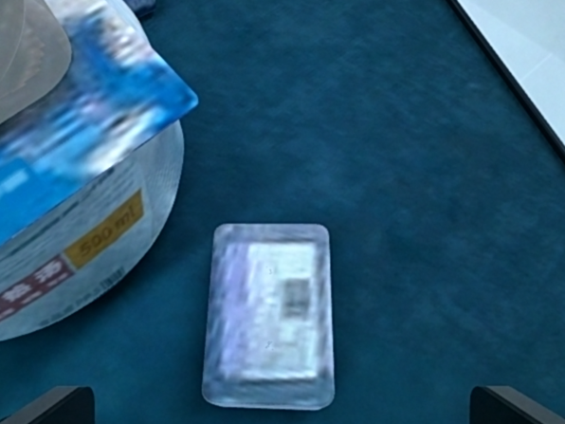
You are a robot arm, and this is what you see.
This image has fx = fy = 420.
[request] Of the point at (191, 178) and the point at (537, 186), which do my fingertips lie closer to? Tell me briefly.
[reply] My pick is the point at (191, 178).
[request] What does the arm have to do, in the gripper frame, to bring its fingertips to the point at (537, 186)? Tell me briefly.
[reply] It's 15.8 cm right, 7.7 cm up and 15.6 cm forward.
